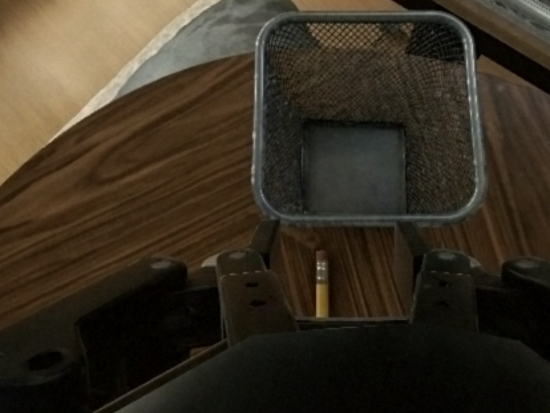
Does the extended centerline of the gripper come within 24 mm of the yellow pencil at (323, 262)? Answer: no
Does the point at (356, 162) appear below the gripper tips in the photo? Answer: no
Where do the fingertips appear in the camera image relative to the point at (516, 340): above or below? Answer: above
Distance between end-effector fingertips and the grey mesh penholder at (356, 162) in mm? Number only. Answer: 153
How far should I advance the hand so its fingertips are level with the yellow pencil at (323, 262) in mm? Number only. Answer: 124
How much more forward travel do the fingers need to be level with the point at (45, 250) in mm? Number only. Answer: 133
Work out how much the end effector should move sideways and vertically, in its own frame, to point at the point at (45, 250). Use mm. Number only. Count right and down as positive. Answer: -177, 47
